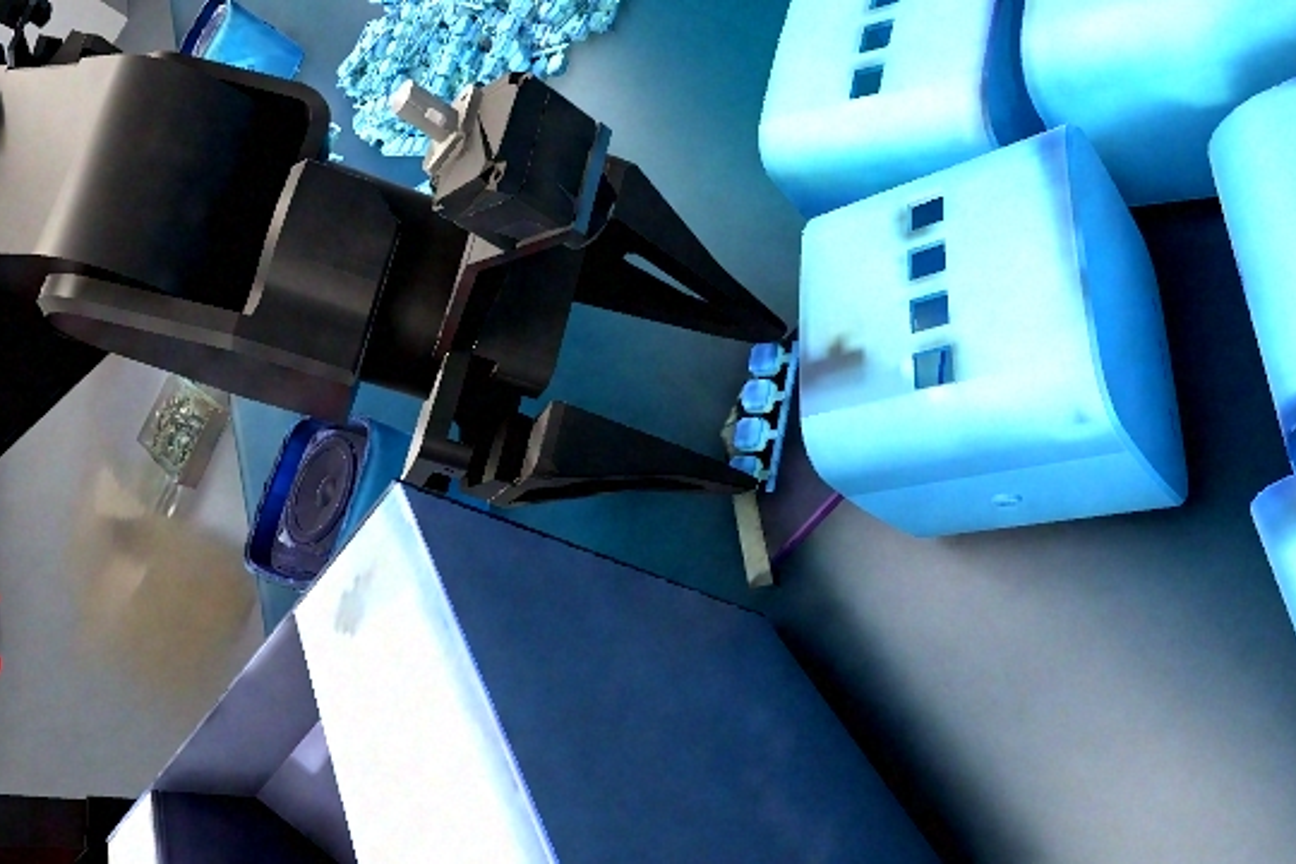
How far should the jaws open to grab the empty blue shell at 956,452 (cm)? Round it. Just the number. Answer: 9
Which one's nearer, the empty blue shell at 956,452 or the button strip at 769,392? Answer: empty blue shell
